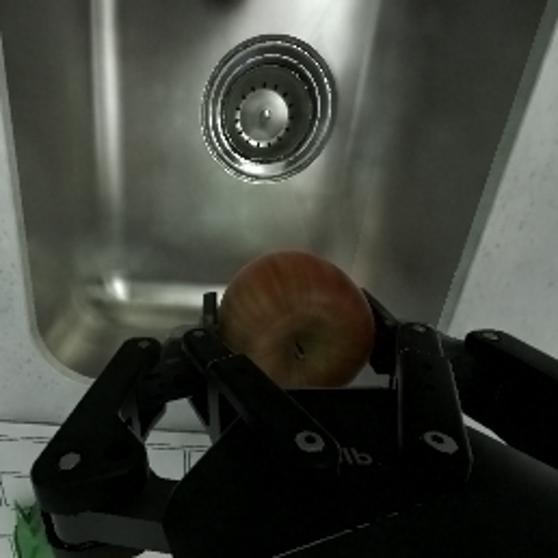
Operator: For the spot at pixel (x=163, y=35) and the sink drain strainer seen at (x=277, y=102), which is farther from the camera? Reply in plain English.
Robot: The sink drain strainer seen at (x=277, y=102), by depth.
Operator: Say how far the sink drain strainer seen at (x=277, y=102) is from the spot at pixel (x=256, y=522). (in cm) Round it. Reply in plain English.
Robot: 36 centimeters
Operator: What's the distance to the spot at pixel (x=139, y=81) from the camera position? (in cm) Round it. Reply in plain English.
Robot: I'd estimate 29 centimeters.
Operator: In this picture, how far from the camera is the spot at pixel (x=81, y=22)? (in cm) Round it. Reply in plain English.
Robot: 25 centimeters, roughly.
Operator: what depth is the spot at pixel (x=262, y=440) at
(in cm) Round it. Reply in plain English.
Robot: Estimated at 8 centimeters.
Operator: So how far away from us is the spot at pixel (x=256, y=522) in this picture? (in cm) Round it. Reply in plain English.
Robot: It's roughly 6 centimeters from the lens.
